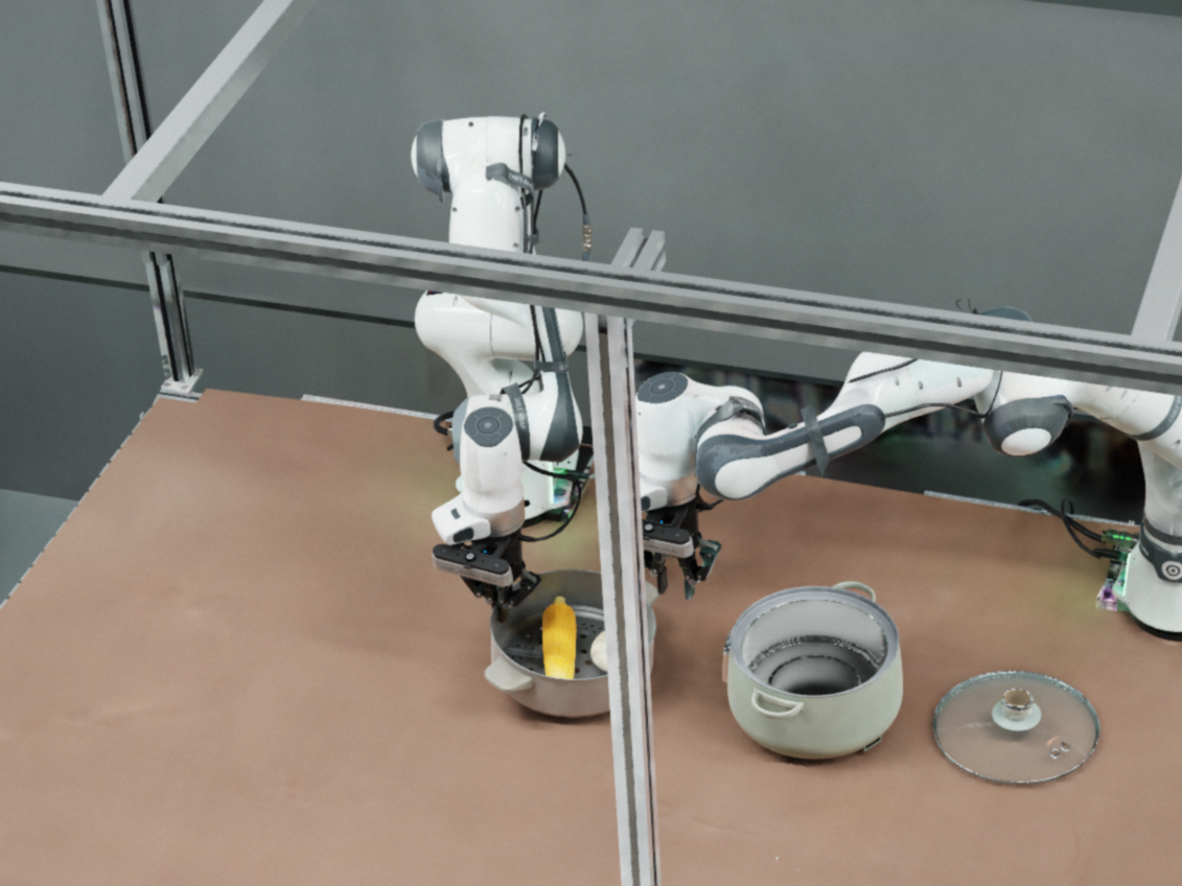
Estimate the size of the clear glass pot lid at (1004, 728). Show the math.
Real size: about 23.7 cm
Edges: (933, 728), (1099, 728)
Apparent size = 1099 - 933 = 166 px
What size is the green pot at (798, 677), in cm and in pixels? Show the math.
Real size: about 25.0 cm
Edges: (727, 683), (901, 661)
Apparent size = sqrt((901 - 727)^2 + (683 - 661)^2) = 175 px
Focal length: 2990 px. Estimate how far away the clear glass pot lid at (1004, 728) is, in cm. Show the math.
Depth = focal length * real size / apparent size = 2990 * 23.7 / 166 = 426.9 cm
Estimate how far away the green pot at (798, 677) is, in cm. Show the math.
Depth = focal length * real size / apparent size = 2990 * 25.0 / 175 = 427.1 cm
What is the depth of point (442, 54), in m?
5.156
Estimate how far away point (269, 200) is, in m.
5.461
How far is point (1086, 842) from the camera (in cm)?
412.4
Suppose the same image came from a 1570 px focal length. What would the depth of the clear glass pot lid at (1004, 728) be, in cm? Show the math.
Depth = focal length * real size / apparent size = 1570 * 23.7 / 166 = 224.2 cm
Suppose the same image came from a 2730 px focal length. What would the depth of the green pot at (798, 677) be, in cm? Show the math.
Depth = focal length * real size / apparent size = 2730 * 25.0 / 175 = 390.0 cm
